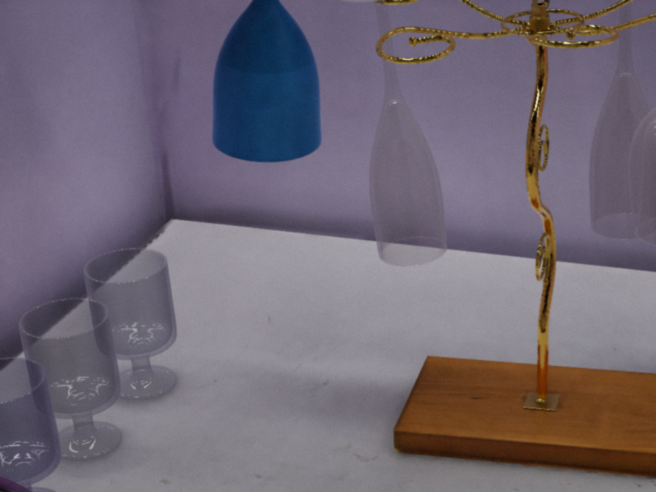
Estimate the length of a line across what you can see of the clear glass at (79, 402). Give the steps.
Real size ~ 12.8 cm
Endpoints: (60, 299), (90, 460)
Size in the image = sqrt((90 - 60)**2 + (460 - 299)**2) = 164 px
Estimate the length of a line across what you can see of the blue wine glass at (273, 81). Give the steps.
Real size ~ 7.7 cm
Endpoints: (213, 81), (319, 81)
Size in the image = 319 - 213 = 106 px
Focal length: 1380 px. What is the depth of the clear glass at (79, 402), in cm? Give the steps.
Distance = focal length * real size / size in the image = 1380 * 12.8 / 164 = 107.7 cm
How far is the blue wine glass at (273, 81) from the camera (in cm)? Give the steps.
Distance = focal length * real size / size in the image = 1380 * 7.7 / 106 = 100.2 cm
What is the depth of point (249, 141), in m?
1.007
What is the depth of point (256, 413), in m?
1.139
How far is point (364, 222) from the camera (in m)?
1.429
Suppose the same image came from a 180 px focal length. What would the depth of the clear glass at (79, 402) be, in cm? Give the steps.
Distance = focal length * real size / size in the image = 180 * 12.8 / 164 = 14.0 cm
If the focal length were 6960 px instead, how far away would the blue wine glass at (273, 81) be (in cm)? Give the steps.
Distance = focal length * real size / size in the image = 6960 * 7.7 / 106 = 505.6 cm
